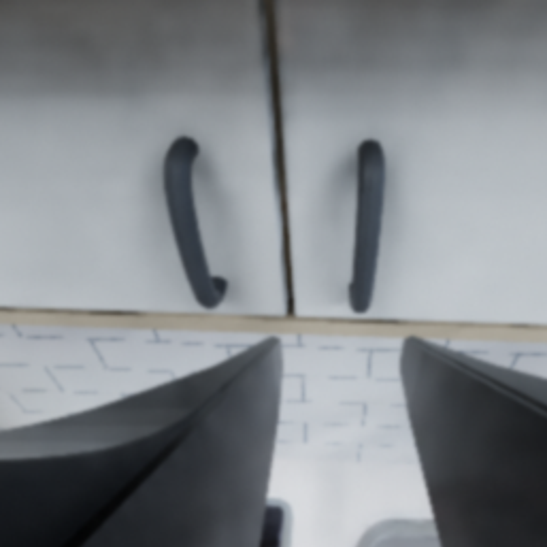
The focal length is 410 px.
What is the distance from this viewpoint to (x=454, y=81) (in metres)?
0.096

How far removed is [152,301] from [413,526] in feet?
1.083

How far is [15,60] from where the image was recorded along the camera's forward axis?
110mm

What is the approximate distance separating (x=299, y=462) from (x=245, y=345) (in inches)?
7.35

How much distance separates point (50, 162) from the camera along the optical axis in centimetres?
13.2

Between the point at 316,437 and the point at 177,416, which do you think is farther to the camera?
the point at 316,437

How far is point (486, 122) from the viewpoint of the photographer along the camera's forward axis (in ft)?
0.335

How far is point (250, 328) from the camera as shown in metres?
0.179

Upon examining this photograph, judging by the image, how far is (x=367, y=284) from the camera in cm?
12.6

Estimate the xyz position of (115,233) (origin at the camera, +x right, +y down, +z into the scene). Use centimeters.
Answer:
(-5.3, -1.5, 15.0)

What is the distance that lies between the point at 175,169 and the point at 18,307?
0.117m

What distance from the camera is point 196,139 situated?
119 millimetres

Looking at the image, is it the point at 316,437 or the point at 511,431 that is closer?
the point at 511,431

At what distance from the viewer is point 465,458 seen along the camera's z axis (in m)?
0.063

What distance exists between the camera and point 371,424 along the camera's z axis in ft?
1.181

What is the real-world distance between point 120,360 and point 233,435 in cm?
29.8

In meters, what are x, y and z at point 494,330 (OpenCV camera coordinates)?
(0.091, 0.023, 0.161)

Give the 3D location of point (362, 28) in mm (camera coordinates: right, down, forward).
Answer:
(22, -58, 91)

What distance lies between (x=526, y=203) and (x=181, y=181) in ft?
0.335

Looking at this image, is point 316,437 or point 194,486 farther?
point 316,437

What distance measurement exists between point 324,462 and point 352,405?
110mm
